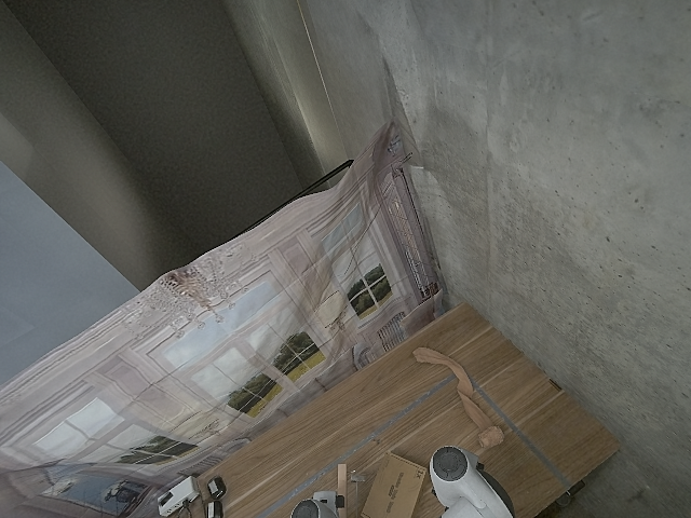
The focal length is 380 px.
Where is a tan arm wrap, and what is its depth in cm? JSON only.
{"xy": [489, 431], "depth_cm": 128.4}
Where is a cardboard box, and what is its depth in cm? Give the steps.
Pixel: (388, 493)
Edge pixels: (373, 483), (421, 501)
Size in the image = √((421 − 373)² + (501 − 483)²) = 51 px
Actual size ≈ 15.8 cm
Depth = focal length × actual size / size in the image = 380 × 15.8 / 51 = 117.7 cm
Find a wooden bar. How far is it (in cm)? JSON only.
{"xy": [341, 479], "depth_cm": 124.2}
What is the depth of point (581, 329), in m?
1.09
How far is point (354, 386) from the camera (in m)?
1.58
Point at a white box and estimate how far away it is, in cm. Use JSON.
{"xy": [180, 499], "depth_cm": 142.2}
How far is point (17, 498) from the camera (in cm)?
108.4
